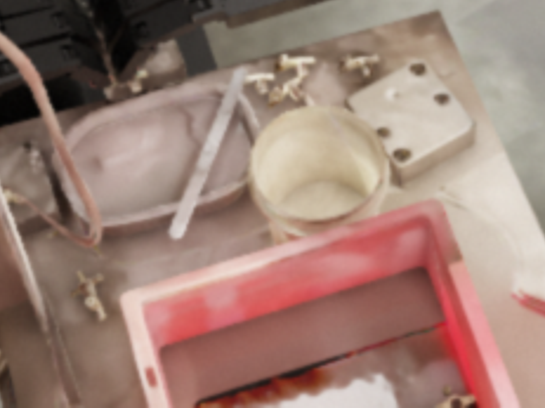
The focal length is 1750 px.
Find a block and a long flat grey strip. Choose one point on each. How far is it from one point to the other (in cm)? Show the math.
Block: at (425, 107), depth ≈ 175.1 cm
Long flat grey strip: at (237, 86), depth ≈ 176.4 cm
Gap across the image ≈ 19.1 cm
Depth gap = 176.4 - 175.1 = 1.3 cm
Straight-line distance = √(gap across the image² + depth gap²) = √(19.1² + 1.3²) = 19.1 cm
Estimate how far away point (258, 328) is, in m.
1.620
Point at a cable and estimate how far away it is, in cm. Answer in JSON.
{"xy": [31, 74], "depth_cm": 142.1}
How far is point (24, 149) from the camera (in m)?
1.762
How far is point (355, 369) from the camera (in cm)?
159.0
